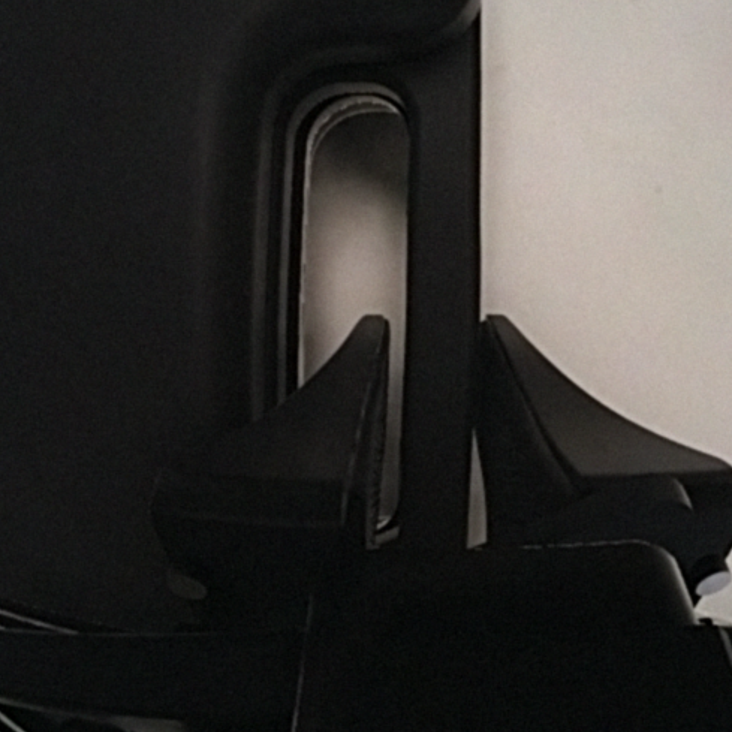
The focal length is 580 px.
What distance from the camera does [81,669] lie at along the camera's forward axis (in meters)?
0.040

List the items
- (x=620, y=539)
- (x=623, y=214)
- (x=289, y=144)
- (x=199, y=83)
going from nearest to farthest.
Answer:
(x=620, y=539), (x=199, y=83), (x=289, y=144), (x=623, y=214)

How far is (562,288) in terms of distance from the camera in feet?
0.447

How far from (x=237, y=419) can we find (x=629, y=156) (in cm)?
11.3

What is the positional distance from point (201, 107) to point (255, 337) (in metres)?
0.041

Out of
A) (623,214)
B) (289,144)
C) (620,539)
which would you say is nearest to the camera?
(620,539)

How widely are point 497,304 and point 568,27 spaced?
0.253 ft

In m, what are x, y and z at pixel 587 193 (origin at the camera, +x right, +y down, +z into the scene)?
(0.055, -0.043, 0.132)

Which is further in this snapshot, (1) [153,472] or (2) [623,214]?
(2) [623,214]

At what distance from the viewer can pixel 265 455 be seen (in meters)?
0.064

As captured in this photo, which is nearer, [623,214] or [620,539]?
[620,539]

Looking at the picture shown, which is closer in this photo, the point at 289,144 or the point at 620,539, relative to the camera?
the point at 620,539

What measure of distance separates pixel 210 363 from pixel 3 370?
0.046 m

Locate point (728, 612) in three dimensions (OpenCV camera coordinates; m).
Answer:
(0.106, 0.077, 0.139)

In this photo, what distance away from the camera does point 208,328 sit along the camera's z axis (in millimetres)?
93

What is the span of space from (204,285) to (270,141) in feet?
0.104

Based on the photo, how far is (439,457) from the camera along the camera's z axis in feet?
0.350

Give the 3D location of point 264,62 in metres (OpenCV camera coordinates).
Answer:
(-0.018, -0.052, 0.089)

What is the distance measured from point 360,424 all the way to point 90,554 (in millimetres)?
65

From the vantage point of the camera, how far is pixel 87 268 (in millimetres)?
93

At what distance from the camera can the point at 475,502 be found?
146 millimetres

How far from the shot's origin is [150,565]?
9.9 cm

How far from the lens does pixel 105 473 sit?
98mm
